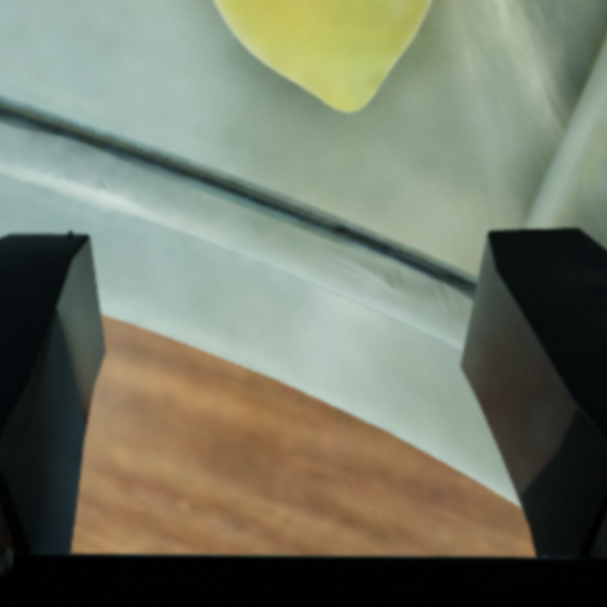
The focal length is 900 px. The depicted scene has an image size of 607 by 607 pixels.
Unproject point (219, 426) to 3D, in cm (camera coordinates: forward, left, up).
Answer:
(29.7, 2.8, -4.0)

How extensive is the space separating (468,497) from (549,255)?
21.2cm

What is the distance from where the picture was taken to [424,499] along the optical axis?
30.6 cm

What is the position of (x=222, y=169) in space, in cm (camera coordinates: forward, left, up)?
(17.4, 1.6, 2.6)

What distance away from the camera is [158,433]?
297mm

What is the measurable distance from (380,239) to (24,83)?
7.3cm

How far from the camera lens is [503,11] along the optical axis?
163 mm

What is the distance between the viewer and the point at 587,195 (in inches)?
5.57

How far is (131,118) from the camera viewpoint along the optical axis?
0.167 metres

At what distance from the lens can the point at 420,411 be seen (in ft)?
0.643

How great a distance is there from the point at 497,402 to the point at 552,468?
0.016m

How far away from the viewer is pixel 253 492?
0.996 ft

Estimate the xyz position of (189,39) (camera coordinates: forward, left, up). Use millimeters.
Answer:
(164, 21, 49)

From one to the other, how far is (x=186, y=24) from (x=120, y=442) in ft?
0.561

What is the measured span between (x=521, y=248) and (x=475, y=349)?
0.017 metres

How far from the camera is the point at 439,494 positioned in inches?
12.02

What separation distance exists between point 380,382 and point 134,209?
6.5 centimetres

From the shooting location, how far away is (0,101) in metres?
0.157
